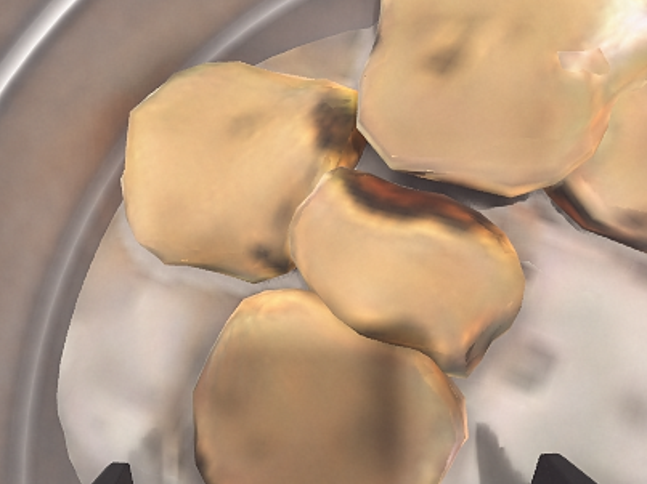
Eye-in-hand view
**Question:** Give the 3D distance separating pixel (138, 340) and pixel (121, 162). Tell me briefly.
**Answer:** distance from pixel (138, 340) to pixel (121, 162) is roughly 4.5 cm

**Question:** Give me the depth of pixel (546, 471). Tell me briefly.
**Answer:** Pixel (546, 471) appears at a camera distance of 9.8 cm.

**Question:** Depth to pixel (121, 162), please. Tell me briefly.
**Answer:** Along the camera's viewing axis, pixel (121, 162) is 14.9 cm out.

**Question:** 20 cm — is pixel (641, 462) closer than that to the camera?
**Answer:** yes

**Question:** Depth estimate for pixel (426, 404), please. Tell me briefly.
**Answer:** The estimated depth of pixel (426, 404) from the camera is 12.6 cm.

